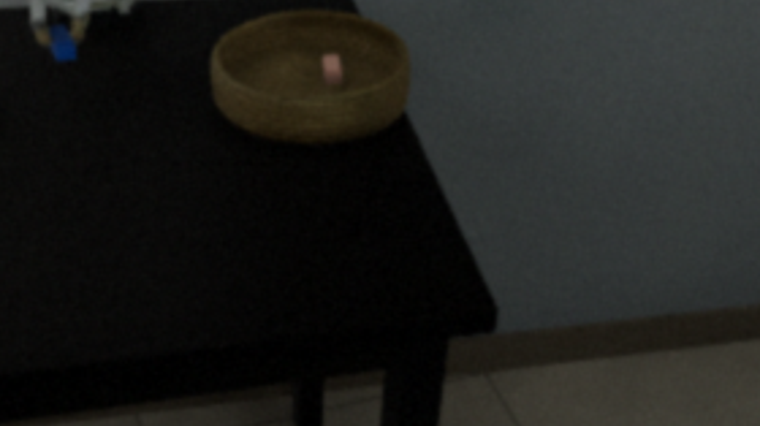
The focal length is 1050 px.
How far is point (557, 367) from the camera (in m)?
1.869
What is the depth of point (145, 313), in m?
0.837
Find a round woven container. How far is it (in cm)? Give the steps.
Pixel: (275, 63)
Opposite edges: (211, 77), (409, 77)
Apparent size = 409 - 211 = 198 px
Physical size ≈ 20.1 cm
Depth = focal length · physical size / apparent size = 1050 · 20.1 / 198 = 106.6 cm
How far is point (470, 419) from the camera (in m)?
1.763
